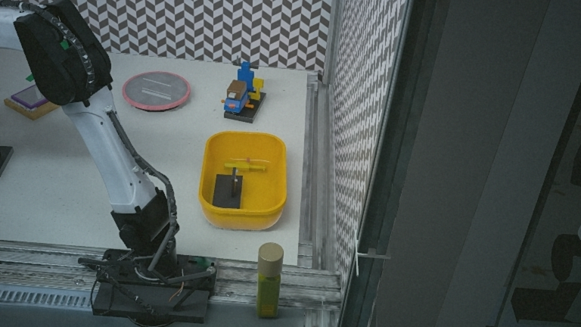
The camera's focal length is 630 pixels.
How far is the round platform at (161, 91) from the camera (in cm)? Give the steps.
Physical size ≈ 15.9 cm
Edge pixels: (122, 91), (190, 91)
Size in the image = 190 − 122 = 68 px
Distance from the camera = focal length × physical size ÷ size in the image = 630 × 15.9 ÷ 68 = 147.3 cm
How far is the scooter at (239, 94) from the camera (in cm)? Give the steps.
Physical size ≈ 13.2 cm
Edge pixels: (234, 114), (250, 62)
Size in the image = √((250 − 234)² + (114 − 62)²) = 54 px
Distance from the camera = focal length × physical size ÷ size in the image = 630 × 13.2 ÷ 54 = 154.0 cm
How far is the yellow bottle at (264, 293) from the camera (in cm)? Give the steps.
Physical size ≈ 3.6 cm
Edge pixels: (256, 293), (278, 295)
Size in the image = √((278 − 256)² + (295 − 293)²) = 22 px
Distance from the camera = focal length × physical size ÷ size in the image = 630 × 3.6 ÷ 22 = 103.1 cm
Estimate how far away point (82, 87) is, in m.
0.872
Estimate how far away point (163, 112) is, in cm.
147.6
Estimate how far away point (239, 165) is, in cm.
131.3
